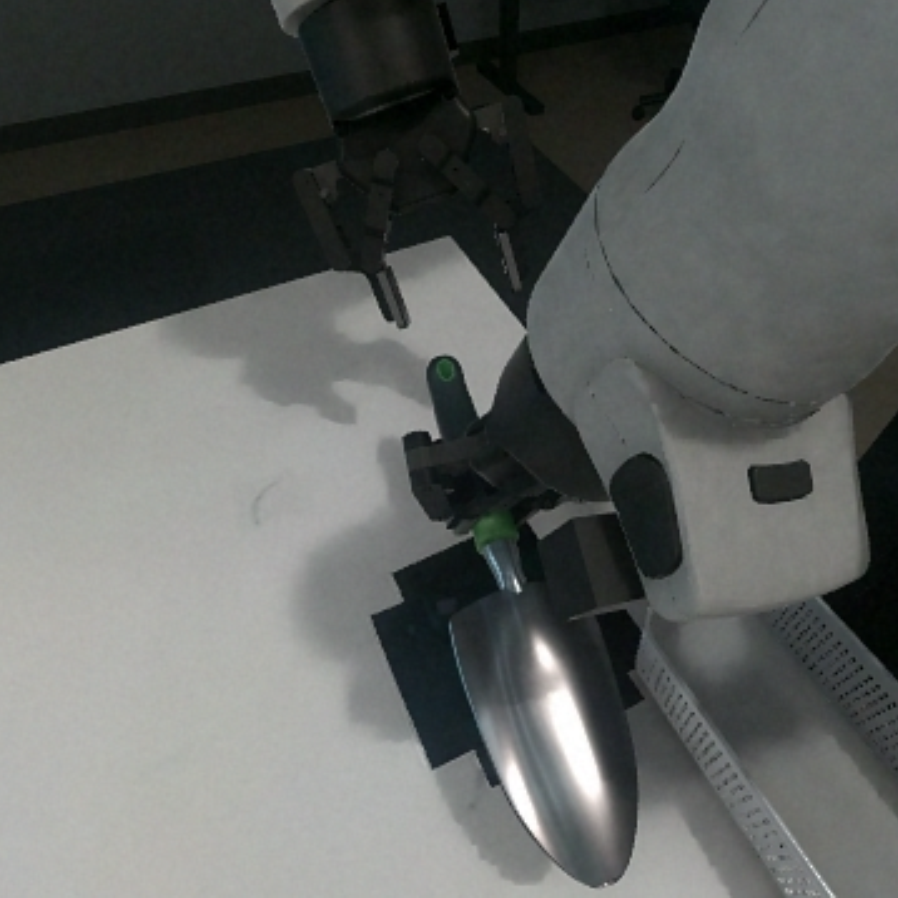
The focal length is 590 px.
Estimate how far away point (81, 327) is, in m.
1.75
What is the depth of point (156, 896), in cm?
30.1
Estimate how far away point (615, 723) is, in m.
0.28
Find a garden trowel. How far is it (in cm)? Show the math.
Location: (568, 716)
Opposite edges: (476, 723), (615, 677)
Size in the image = sqrt((615 - 476)**2 + (723 - 677)**2) = 146 px
True size ~ 7.2 cm
Depth = focal length * true size / size in the image = 590 * 7.2 / 146 = 29.1 cm
